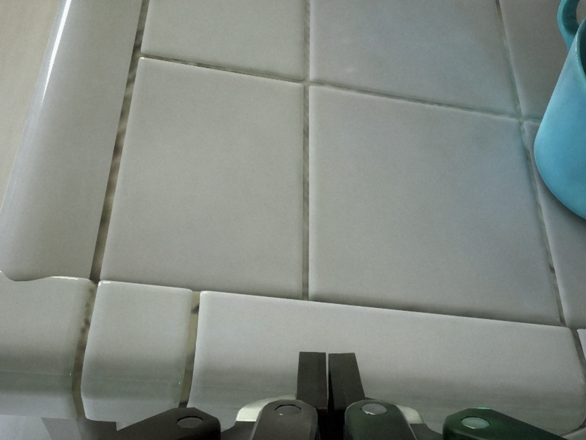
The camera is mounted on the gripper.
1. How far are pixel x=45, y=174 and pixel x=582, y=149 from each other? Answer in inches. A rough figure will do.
9
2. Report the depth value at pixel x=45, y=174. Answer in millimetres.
259
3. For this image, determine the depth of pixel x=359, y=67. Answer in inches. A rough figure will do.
13
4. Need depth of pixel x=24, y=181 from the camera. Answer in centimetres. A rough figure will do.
26
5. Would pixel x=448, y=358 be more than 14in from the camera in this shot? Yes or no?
No.
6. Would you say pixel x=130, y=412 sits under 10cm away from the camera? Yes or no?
No.
